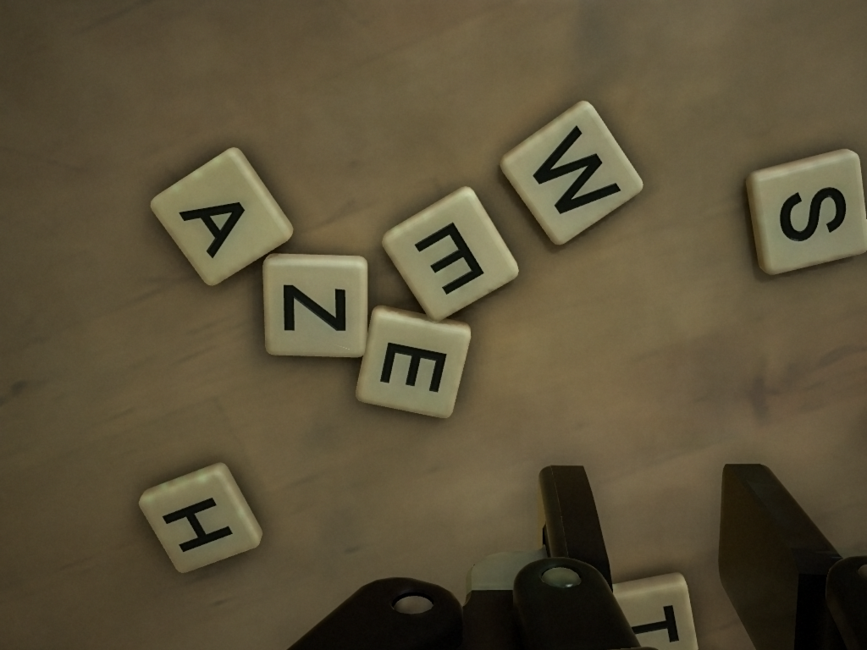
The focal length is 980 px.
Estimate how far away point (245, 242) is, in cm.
17.6
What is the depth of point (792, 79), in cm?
17.0
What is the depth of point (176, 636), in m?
0.212
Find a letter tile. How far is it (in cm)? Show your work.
Position in the image: (228, 232)
Edge pixels: (191, 172), (252, 262)
Apparent size = √((252 − 191)² + (262 − 172)²) = 109 px
True size ≈ 1.9 cm
Distance = focal length × true size ÷ apparent size = 980 × 1.9 ÷ 109 = 17.1 cm
